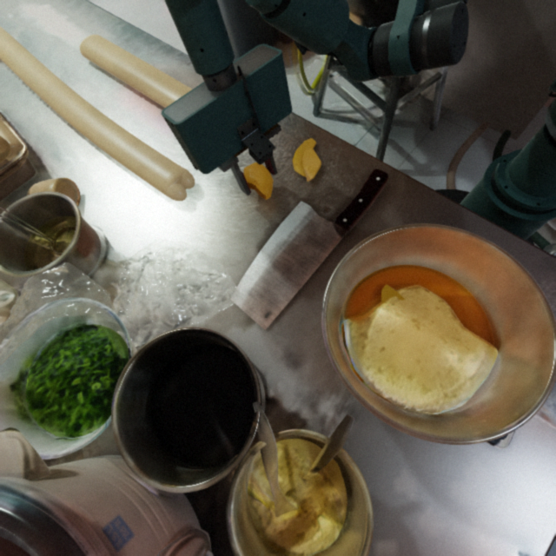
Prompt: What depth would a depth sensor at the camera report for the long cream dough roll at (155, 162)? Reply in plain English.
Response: 51.8 centimeters, roughly.

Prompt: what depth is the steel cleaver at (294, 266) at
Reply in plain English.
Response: The steel cleaver at (294, 266) sits about 46.1 centimeters away.

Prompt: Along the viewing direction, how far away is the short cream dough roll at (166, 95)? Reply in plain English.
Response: The short cream dough roll at (166, 95) sits about 57.6 centimeters away.

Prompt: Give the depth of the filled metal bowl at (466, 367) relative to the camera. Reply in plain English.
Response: About 34.1 centimeters.

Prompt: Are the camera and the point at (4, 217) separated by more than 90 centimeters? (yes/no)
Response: no

